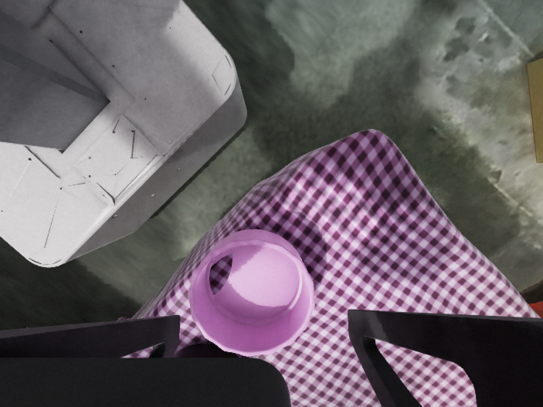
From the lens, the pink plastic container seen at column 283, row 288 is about 12.5 centimeters away.
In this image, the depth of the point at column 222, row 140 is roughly 44.2 centimeters.
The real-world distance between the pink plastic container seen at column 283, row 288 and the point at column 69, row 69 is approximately 39.8 centimeters.
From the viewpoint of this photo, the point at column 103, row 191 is 30.8 centimeters away.
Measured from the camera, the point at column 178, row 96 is 29.1 centimeters away.
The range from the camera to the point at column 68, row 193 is 30.6 centimeters.
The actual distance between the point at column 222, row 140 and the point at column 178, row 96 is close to 15.5 centimeters.
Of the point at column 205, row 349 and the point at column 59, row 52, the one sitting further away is the point at column 59, row 52.
